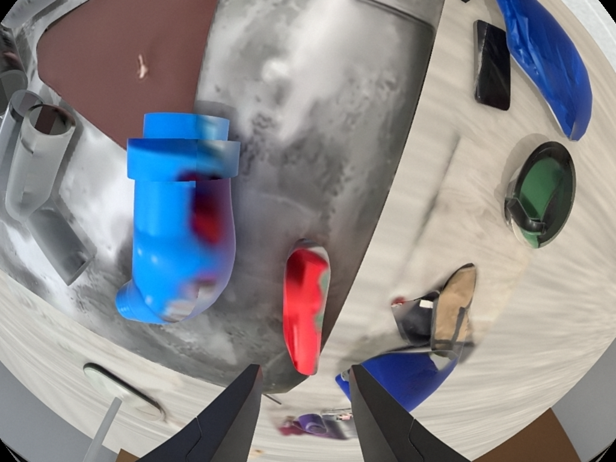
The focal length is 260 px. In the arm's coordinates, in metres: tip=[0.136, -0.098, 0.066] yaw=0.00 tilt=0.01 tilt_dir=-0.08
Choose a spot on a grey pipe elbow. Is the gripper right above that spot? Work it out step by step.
Grey pipe elbow: at (36, 204)
Spot straight below the gripper: (305, 344)
Gap right in the image: about -0.135 m
Gap up in the image: about 0.067 m
Image right, in the arm's axes = (cos(yaw), sin(yaw)) = (cos(0.00), sin(0.00)) = (1.000, 0.000)
Image up, in the arm's axes = (-sin(yaw), cos(yaw)) = (0.000, 1.000)
Move = gap right * image right + gap up * image up = -0.135 * (1.000, 0.000) + 0.067 * (0.000, 1.000) = (-0.135, 0.067) m
Target = tip + move = (0.136, -0.098) + (-0.135, 0.067) = (0.001, -0.031) m
Length of the move = sqrt((-0.135)^2 + 0.067^2) = 0.151 m
Lined up (within 0.02 m)? 0.151 >= 0.02, so no
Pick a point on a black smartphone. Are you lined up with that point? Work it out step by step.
Black smartphone: at (492, 65)
Spot straight below the gripper: (305, 344)
Gap right in the image: about 0.284 m
Gap up in the image: about 0.219 m
Image right, in the arm's axes = (cos(yaw), sin(yaw)) = (cos(0.00), sin(0.00)) = (1.000, 0.000)
Image up, in the arm's axes = (-sin(yaw), cos(yaw)) = (0.000, 1.000)
Move = gap right * image right + gap up * image up = 0.284 * (1.000, 0.000) + 0.219 * (0.000, 1.000) = (0.284, 0.219) m
Target = tip + move = (0.136, -0.098) + (0.284, 0.219) = (0.420, 0.121) m
Length of the move = sqrt(0.284^2 + 0.219^2) = 0.359 m
Lined up (within 0.02 m)? 0.359 >= 0.02, so no
